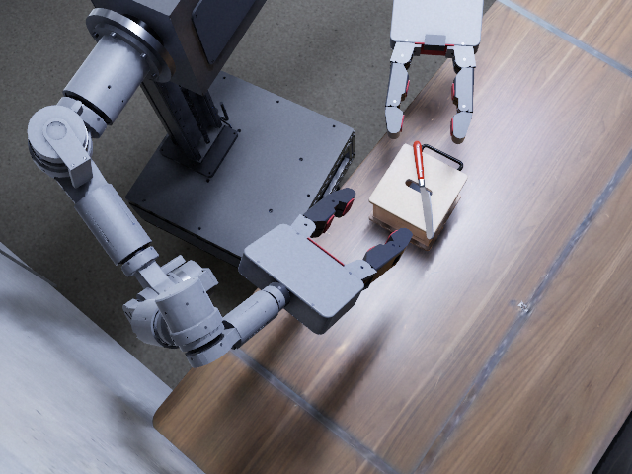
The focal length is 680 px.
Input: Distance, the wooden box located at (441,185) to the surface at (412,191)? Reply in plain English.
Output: The surface at (412,191) lies at a distance from the wooden box located at (441,185) of about 0.2 feet.
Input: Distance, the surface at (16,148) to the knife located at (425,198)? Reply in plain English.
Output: The knife located at (425,198) lies at a distance from the surface at (16,148) of about 6.1 feet.
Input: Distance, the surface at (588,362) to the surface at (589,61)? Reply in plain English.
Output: The surface at (589,61) lies at a distance from the surface at (588,362) of about 2.3 feet.
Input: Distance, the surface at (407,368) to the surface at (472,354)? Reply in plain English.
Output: The surface at (472,354) lies at a distance from the surface at (407,368) of about 0.4 feet.
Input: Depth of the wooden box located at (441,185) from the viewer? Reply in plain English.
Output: Measured from the camera, the wooden box located at (441,185) is 4.5 feet away.
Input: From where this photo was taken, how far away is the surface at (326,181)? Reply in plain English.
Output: Seen from the camera, the surface at (326,181) lies at a depth of 6.7 feet.
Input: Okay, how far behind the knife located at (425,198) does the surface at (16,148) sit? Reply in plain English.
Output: Along the optical axis, the surface at (16,148) is offset behind the knife located at (425,198) by 4.1 feet.
